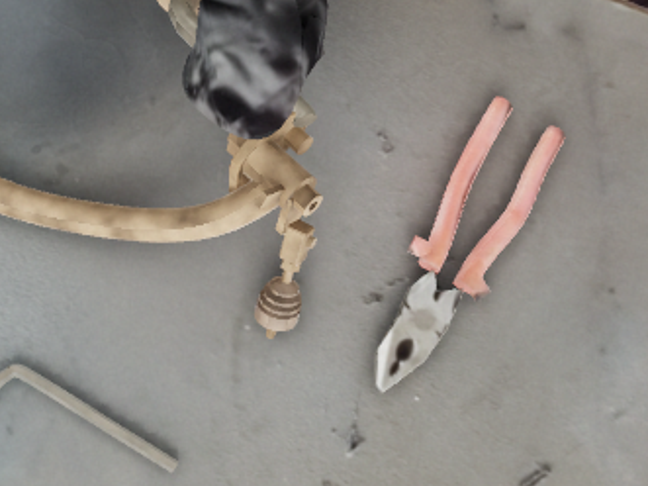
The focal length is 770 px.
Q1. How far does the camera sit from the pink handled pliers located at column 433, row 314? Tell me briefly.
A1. I'd estimate 48.0 cm.

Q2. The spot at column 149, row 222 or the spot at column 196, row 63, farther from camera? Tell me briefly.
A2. That would be the spot at column 149, row 222.

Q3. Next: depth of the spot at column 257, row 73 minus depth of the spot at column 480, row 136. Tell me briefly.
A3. -18.9 cm.

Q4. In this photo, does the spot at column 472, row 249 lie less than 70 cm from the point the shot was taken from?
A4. yes

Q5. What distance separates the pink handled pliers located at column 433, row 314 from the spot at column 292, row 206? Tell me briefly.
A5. Looks like 12.2 cm.

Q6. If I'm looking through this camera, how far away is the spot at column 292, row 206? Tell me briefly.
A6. 42.1 cm.

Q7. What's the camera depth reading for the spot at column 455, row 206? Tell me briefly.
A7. Close to 49.2 cm.

